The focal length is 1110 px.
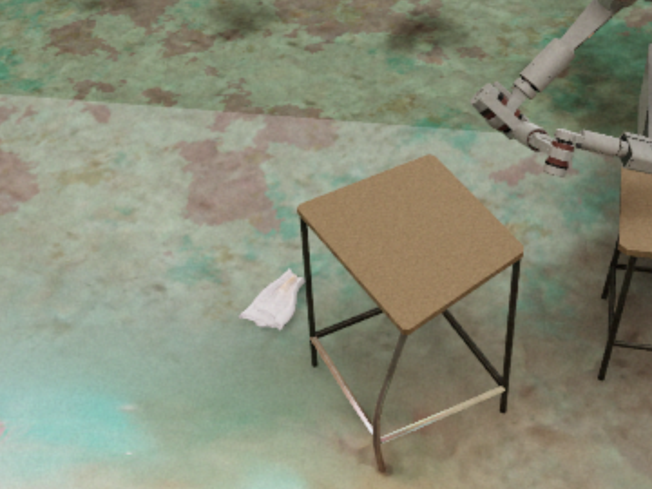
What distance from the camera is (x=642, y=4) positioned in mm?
3917

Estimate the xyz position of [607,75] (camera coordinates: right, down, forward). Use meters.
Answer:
(0.884, -0.537, 3.630)

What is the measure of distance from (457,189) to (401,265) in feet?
0.87

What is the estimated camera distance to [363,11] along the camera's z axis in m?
3.99

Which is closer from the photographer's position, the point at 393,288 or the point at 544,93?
the point at 393,288

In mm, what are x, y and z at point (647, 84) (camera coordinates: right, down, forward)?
(817, -412, 2955)

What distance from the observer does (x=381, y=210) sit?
7.941 ft

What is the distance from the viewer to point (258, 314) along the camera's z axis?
291.9 centimetres

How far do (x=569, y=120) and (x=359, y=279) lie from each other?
144.3 centimetres

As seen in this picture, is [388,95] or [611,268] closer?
[611,268]

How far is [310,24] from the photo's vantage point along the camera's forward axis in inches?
155.61

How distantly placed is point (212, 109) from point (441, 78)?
2.456ft

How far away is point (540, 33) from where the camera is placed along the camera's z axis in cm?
382.4

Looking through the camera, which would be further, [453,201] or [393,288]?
[453,201]

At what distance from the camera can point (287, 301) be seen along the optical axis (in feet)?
9.63

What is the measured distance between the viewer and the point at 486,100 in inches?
103.48

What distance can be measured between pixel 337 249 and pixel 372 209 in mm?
143
